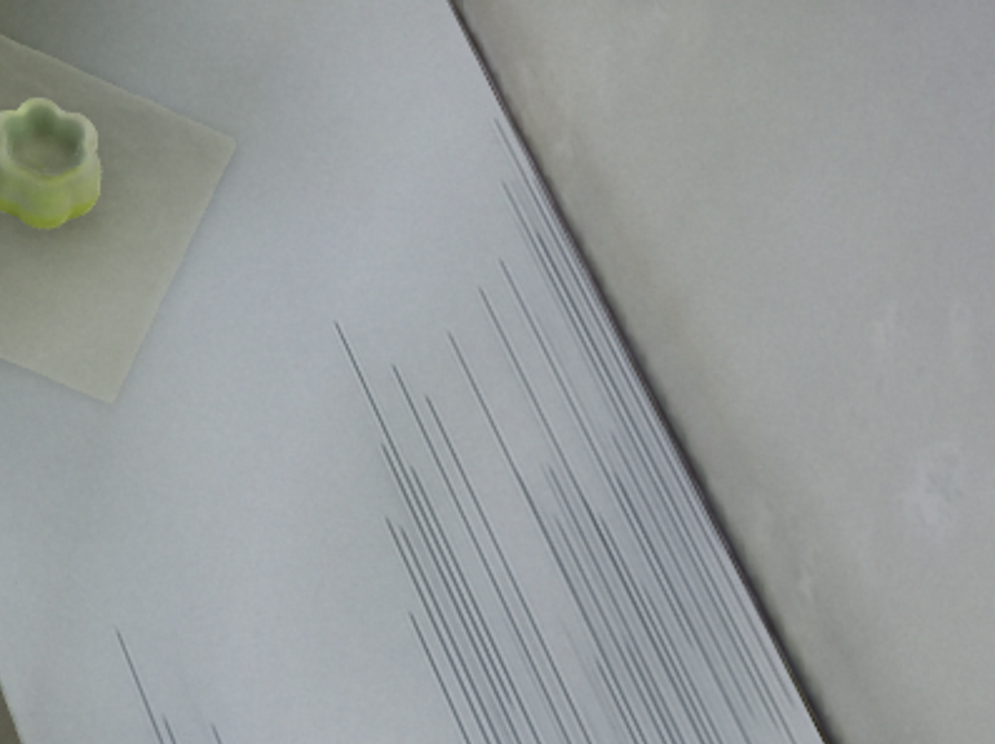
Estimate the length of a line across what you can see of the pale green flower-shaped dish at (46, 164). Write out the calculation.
Physical size ~ 5.7 cm
Edge pixels: (40, 98), (40, 227)
Apparent size = 227 - 98 = 129 px
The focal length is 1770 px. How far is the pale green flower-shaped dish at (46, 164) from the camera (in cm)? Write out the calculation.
Depth = focal length * physical size / apparent size = 1770 * 5.7 / 129 = 78.2 cm
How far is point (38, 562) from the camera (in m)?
0.732
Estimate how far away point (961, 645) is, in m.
0.751
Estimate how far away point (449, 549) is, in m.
0.795
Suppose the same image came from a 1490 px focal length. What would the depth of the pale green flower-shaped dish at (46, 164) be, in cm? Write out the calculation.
Depth = focal length * physical size / apparent size = 1490 * 5.7 / 129 = 65.8 cm
